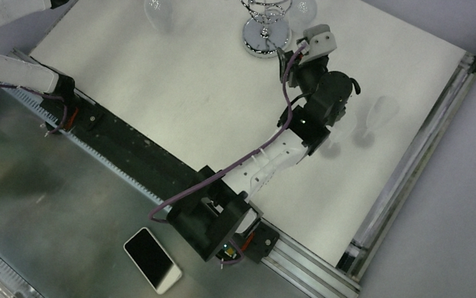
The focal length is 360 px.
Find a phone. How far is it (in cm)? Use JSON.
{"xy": [150, 261], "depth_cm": 90.4}
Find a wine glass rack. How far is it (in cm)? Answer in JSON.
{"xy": [275, 28], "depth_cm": 105.9}
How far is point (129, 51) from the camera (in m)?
1.105
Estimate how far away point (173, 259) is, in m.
0.910
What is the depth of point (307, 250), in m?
0.888
